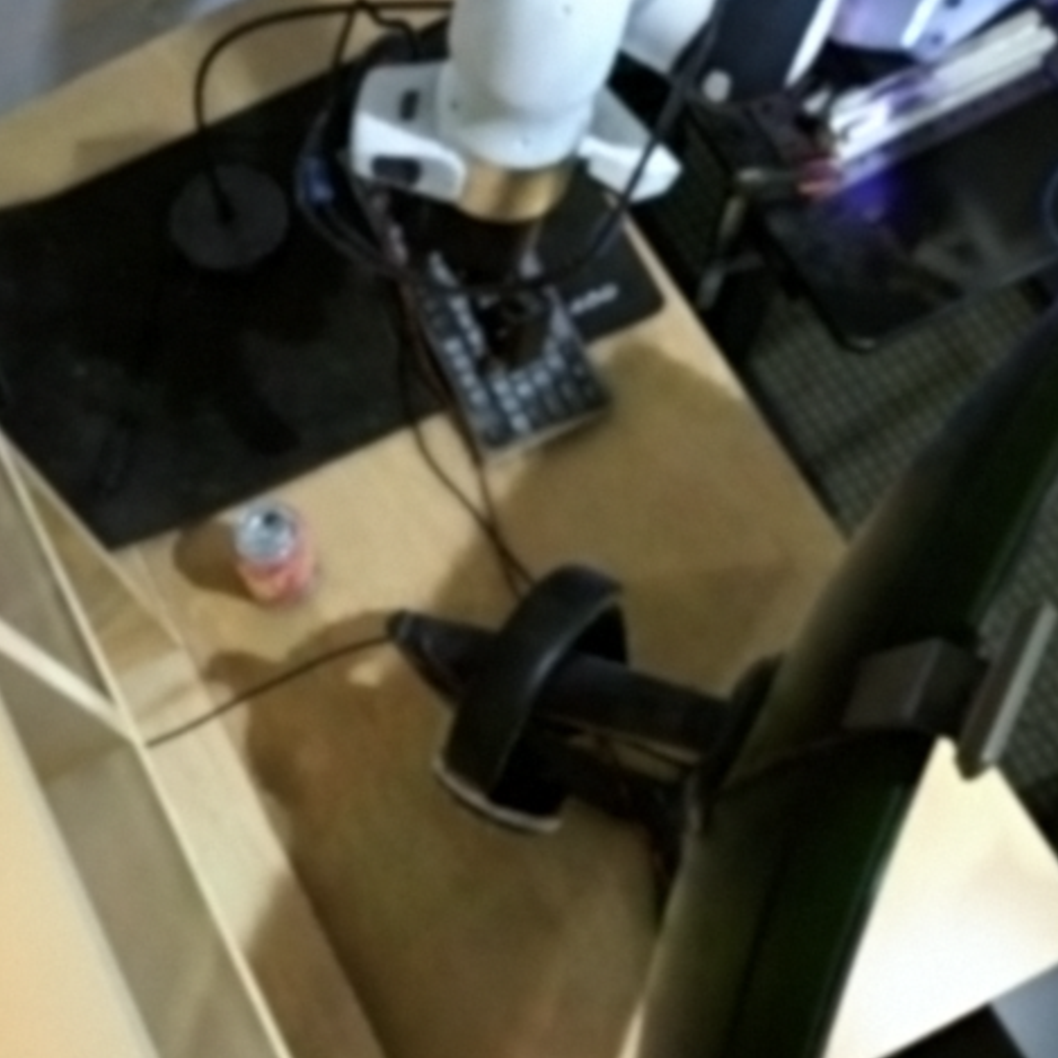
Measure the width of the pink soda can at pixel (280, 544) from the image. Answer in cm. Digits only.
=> 6.5
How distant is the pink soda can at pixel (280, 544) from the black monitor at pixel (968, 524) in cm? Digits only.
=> 58.6
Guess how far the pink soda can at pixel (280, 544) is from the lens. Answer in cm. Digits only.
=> 108.6
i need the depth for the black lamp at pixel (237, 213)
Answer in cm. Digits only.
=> 126.9
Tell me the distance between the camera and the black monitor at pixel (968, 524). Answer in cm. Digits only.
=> 62.4
